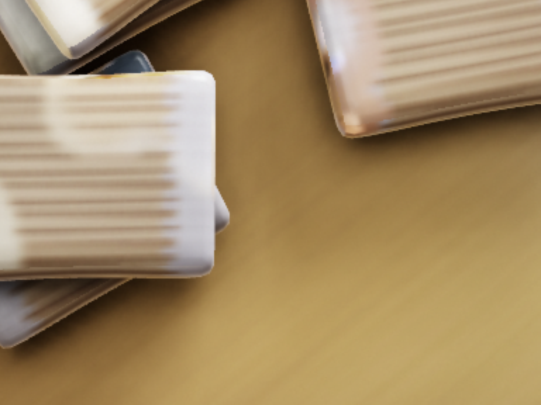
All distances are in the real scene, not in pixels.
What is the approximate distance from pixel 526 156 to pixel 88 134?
122mm

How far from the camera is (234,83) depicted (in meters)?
0.891

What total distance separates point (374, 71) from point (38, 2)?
9.1cm

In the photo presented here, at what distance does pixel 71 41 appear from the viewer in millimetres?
858

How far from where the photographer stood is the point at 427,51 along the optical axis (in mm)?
879

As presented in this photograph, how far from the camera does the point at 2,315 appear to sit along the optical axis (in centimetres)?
85.9

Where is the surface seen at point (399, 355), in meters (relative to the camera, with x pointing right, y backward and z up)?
(0.034, -0.881, -0.041)

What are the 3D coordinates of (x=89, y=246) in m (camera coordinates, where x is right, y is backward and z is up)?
(-0.046, -0.848, -0.011)

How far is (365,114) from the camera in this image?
874 mm

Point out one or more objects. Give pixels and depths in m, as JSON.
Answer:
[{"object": "packet", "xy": [47, 190], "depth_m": 0.850}]

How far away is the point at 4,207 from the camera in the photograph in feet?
2.783

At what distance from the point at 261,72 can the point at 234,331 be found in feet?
0.232

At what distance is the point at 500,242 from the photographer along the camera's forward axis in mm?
888

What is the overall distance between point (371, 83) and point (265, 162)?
3.7 centimetres

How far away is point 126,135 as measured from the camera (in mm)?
854
